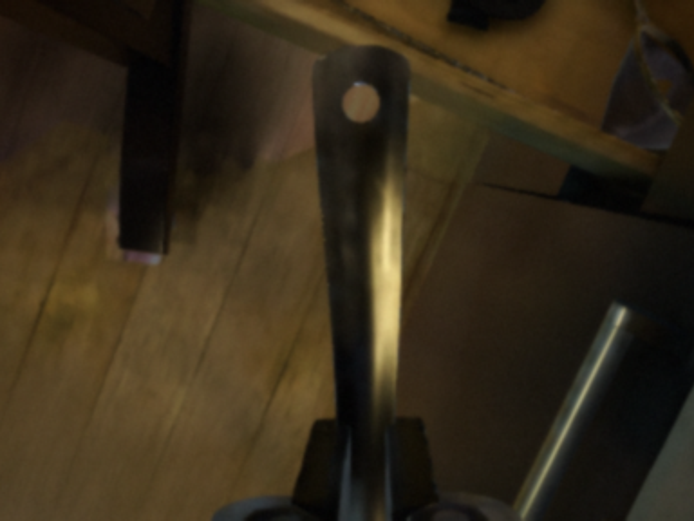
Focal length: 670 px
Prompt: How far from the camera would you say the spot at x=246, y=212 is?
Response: about 1104 mm

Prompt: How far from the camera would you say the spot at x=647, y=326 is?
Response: about 257 mm

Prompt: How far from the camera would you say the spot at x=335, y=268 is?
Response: about 120 mm

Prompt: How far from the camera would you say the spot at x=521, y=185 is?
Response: about 656 mm

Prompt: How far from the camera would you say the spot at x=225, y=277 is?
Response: about 1121 mm

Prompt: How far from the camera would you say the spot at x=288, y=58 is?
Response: about 1068 mm

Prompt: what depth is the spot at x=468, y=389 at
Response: about 539 mm

